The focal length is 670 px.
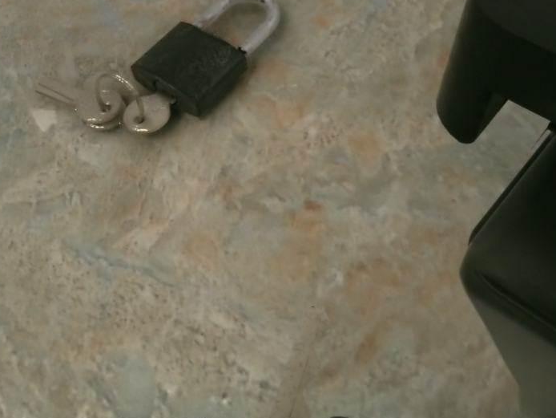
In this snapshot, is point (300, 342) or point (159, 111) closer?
point (300, 342)

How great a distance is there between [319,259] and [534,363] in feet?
0.407

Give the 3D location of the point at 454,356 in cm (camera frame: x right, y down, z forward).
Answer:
(4.9, 4.1, 18.6)

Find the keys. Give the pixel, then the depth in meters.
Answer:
(104, 111), 0.238 meters

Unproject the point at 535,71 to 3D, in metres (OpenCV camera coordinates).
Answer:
(0.019, -0.010, 0.049)

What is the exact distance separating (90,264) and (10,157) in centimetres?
5.6

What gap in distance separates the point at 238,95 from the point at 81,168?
0.201ft

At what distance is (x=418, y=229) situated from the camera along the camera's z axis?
20.8cm

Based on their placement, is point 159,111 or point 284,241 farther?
point 159,111

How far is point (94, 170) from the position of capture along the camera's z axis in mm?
229

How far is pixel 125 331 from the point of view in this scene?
19.8 cm

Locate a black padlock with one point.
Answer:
(209, 60)

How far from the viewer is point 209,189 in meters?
0.221

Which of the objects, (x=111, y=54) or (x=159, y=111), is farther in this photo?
(x=111, y=54)

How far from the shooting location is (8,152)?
0.236 meters

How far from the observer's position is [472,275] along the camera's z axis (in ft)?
0.232

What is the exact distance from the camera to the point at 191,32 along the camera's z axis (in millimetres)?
242

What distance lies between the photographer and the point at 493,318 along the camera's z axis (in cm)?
7.7

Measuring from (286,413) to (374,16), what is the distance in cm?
18.9
